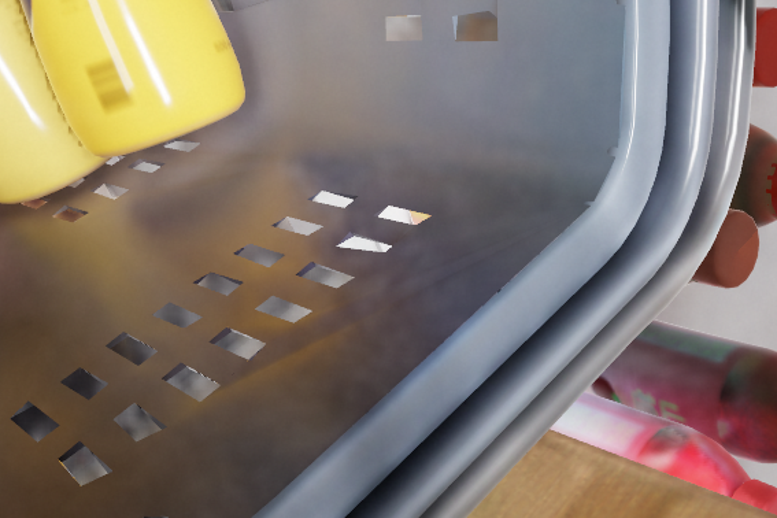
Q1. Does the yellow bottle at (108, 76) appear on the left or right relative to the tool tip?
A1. Left

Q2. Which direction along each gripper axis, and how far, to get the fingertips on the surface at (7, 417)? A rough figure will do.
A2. Left 15 centimetres / down 10 centimetres / forward 14 centimetres

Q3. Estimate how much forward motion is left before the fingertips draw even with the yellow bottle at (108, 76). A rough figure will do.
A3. About 26 centimetres

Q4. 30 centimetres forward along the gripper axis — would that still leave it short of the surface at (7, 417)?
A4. No

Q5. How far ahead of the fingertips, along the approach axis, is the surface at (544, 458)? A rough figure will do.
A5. About 17 centimetres

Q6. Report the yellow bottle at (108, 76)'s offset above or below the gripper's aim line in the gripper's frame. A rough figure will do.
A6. Down 4 centimetres

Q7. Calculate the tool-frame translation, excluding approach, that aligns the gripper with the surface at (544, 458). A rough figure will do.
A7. Right 1 centimetre / down 14 centimetres

